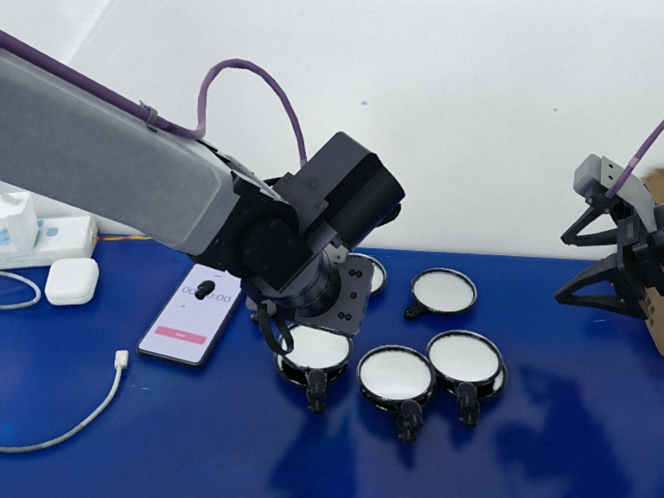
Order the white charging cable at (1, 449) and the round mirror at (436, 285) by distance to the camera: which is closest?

the white charging cable

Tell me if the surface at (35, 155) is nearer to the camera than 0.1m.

no

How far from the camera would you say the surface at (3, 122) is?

about 0.263m

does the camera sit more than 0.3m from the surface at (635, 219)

yes

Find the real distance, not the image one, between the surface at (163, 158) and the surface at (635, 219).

about 0.454m

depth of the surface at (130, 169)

about 0.314m

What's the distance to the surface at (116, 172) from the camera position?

about 0.310m

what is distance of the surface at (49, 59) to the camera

about 0.282m

